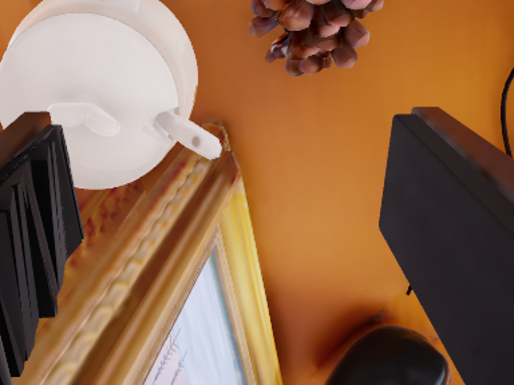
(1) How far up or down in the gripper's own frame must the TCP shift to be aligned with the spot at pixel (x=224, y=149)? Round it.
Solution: The TCP, moving up or down in the gripper frame to center on the spot at pixel (x=224, y=149), needs to go 8 centimeters down.
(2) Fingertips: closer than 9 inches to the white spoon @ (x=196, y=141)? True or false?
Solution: True.
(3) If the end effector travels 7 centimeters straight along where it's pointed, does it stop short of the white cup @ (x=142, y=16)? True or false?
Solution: True.
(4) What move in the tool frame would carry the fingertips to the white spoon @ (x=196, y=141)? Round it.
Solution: Left by 1 centimeter, down by 4 centimeters, forward by 13 centimeters.
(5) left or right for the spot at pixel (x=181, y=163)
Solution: Left.
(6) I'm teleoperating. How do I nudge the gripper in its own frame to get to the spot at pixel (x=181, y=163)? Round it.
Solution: The hand-frame displacement from the fingertips to the spot at pixel (x=181, y=163) is 2 centimeters left, 7 centimeters down and 18 centimeters forward.
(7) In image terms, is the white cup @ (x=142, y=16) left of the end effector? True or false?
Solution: True.
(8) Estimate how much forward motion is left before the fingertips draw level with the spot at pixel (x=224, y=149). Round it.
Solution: 21 centimeters.
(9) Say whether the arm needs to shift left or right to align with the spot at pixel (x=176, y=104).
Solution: Left.
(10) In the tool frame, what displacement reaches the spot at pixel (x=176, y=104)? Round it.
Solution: The TCP reaches the spot at pixel (x=176, y=104) after a tool-frame translation of 2 centimeters left, 3 centimeters down and 15 centimeters forward.
